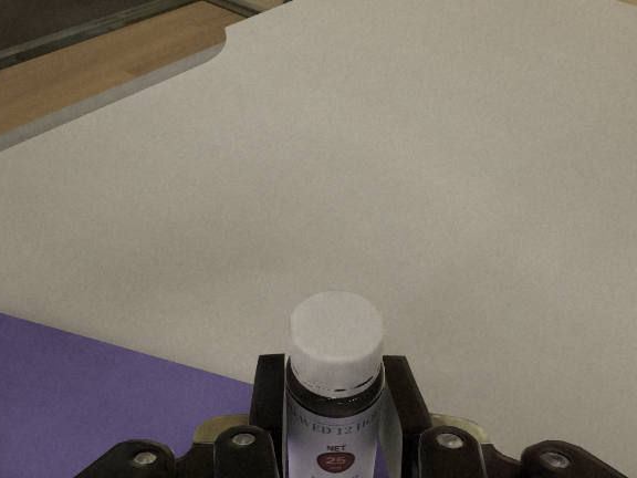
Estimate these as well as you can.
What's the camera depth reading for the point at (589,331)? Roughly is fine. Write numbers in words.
Thirty centimetres.
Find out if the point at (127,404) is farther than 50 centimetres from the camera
Nope.
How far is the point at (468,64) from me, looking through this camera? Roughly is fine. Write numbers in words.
Fifty centimetres.
